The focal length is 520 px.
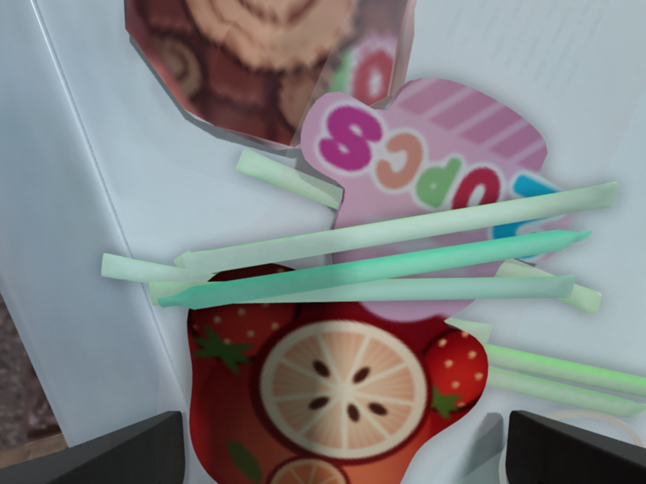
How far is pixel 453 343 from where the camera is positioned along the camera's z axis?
0.103 metres

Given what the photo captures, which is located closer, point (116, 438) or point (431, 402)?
point (116, 438)

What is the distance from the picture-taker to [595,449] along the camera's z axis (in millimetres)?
73

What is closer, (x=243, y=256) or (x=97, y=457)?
(x=97, y=457)

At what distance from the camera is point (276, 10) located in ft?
0.308

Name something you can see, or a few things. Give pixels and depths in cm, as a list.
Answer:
- loose green stick [375,238]: 9.2 cm
- loose teal stick [359,274]: 9.1 cm
- rubber band [587,414]: 11.3 cm

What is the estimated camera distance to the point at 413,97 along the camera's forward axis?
9.0 cm

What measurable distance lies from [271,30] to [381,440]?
84mm

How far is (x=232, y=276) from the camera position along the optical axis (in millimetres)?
98

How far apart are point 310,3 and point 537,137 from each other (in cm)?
4.8

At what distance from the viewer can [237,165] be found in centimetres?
9.9

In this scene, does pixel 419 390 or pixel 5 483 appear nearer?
pixel 5 483

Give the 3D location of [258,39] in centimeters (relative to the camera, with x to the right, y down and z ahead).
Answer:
(-1.2, -3.7, 9.6)

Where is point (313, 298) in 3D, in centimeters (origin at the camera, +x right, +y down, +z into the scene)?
(-0.2, 1.0, 9.4)

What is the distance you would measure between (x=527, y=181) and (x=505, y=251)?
1.4 centimetres

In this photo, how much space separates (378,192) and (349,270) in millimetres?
15

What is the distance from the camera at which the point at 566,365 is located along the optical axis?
109mm

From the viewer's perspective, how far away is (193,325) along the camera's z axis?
10.0 centimetres
